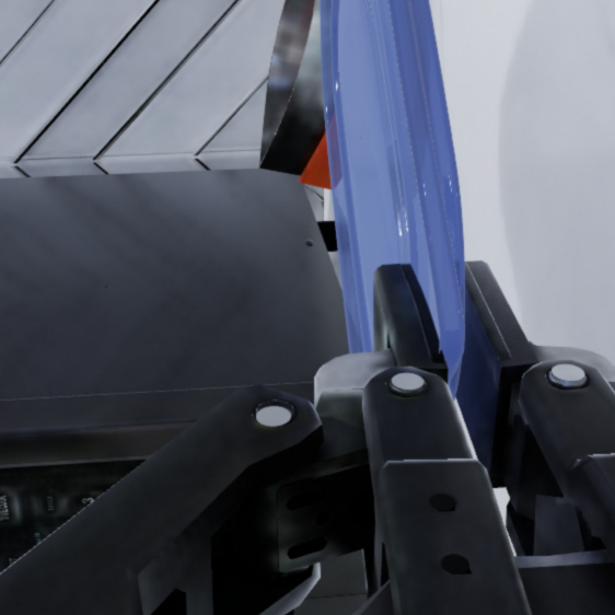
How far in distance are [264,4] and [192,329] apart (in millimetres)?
358

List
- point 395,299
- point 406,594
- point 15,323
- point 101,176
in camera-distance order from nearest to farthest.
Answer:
point 406,594 → point 395,299 → point 15,323 → point 101,176

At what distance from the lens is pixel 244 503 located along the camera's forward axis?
124 mm

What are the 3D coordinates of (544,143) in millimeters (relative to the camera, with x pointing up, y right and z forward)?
(47, 68, 277)

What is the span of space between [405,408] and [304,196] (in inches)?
22.91

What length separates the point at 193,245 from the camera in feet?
2.007

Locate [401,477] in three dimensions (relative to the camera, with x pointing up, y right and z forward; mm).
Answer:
(-18, 10, 104)

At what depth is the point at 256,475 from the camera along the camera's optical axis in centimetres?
11.5

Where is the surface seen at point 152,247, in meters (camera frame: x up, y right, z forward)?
(0.038, -0.098, 0.609)

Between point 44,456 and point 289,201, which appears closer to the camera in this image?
point 44,456

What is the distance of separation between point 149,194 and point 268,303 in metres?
0.211

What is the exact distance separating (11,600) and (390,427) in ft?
0.158

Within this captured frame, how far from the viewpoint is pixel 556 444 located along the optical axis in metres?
0.118

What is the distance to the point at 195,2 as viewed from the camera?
752 mm

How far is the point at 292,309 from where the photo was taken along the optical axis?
0.527 meters

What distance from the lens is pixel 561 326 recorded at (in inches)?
10.75

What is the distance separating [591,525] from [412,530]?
2.3cm

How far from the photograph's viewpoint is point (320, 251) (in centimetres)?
60.2

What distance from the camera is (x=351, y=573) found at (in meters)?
0.469

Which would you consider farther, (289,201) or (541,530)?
(289,201)

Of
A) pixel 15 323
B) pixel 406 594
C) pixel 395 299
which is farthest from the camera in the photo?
pixel 15 323

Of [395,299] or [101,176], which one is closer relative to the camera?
[395,299]

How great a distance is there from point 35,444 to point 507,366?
1.056 ft
